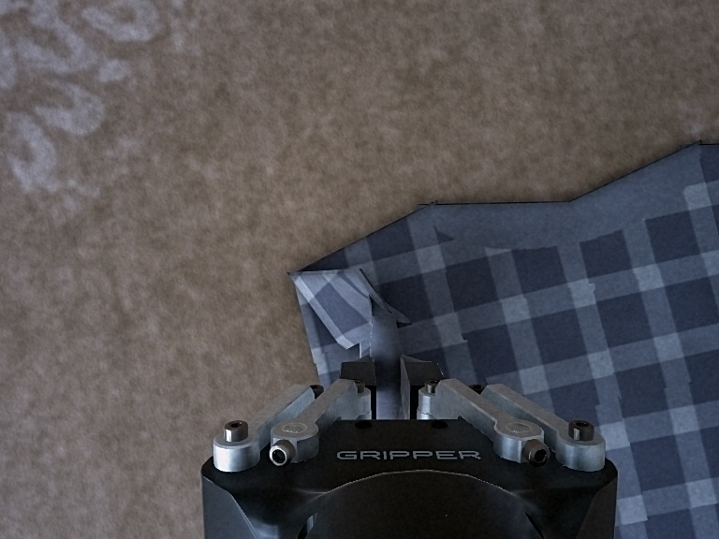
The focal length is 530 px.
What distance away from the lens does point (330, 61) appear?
316 millimetres

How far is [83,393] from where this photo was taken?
0.982 ft

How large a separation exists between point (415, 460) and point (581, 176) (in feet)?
0.80

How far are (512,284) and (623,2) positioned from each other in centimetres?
18.6

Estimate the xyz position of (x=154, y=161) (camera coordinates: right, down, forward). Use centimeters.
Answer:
(-12.1, -6.4, 31.1)

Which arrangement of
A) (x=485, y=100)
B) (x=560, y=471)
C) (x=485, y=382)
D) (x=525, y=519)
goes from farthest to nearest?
(x=485, y=100) > (x=485, y=382) > (x=560, y=471) > (x=525, y=519)

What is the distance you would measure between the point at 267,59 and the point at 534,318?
218 mm

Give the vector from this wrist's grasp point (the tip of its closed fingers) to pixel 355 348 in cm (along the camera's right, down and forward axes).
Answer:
(-1.4, 0.4, 6.2)

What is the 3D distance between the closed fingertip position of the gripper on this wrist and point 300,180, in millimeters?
128

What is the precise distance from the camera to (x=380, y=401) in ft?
0.71

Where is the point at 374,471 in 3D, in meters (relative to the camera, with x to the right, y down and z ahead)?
(0.003, 0.044, 0.115)

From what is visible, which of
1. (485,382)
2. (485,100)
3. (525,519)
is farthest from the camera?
(485,100)

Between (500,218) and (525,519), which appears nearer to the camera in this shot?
(525,519)

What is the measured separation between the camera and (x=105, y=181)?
0.31m

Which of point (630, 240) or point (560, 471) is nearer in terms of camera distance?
point (560, 471)

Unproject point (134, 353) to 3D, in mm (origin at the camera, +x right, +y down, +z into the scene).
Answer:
(-129, 48, 301)

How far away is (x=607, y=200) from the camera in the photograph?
11.95 inches

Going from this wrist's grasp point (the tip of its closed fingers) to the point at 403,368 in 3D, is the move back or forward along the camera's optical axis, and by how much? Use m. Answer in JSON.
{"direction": "back", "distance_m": 0.036}

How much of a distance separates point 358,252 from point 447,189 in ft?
0.21

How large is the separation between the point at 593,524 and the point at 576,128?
259 millimetres

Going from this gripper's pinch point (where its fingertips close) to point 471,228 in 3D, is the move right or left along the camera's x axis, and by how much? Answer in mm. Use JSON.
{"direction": "right", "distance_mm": 53}

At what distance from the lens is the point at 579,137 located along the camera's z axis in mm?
312

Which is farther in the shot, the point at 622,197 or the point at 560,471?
the point at 622,197

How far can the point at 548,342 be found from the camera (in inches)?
11.68

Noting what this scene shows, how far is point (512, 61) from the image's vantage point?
316 millimetres

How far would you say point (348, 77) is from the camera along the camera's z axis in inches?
12.42

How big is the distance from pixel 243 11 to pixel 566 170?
216 mm
